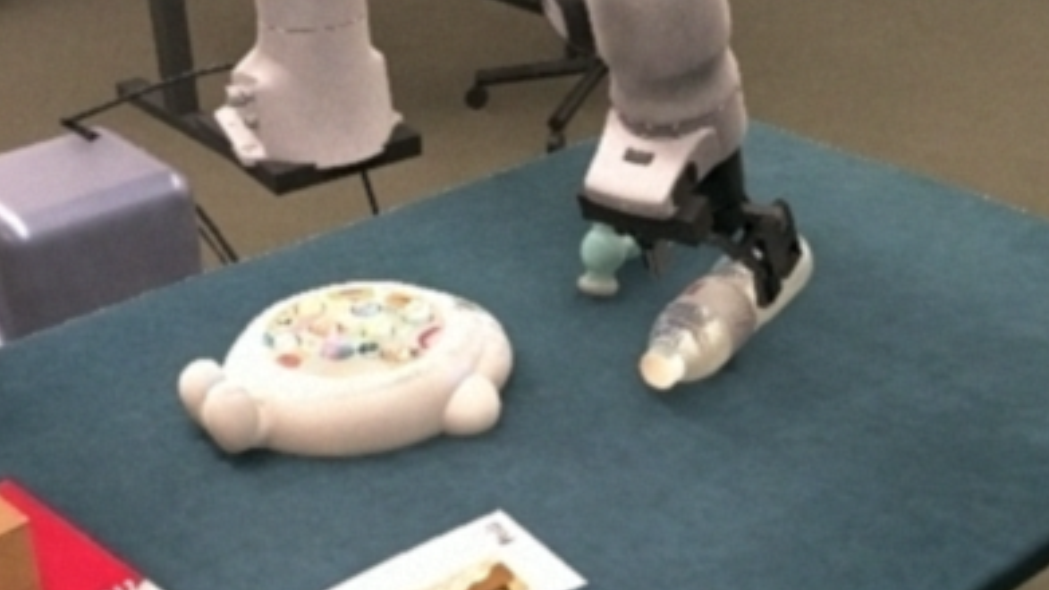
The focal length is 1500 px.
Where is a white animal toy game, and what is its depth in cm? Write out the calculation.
Pixel: (277, 390)
Endpoints: (185, 368), (509, 368)
Apparent size = 509 - 185 = 324 px
Actual size ≈ 24.4 cm
Depth = focal length · actual size / apparent size = 1500 · 24.4 / 324 = 113.0 cm
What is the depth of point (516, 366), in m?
1.192
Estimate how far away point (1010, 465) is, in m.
1.040
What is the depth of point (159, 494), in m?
1.061
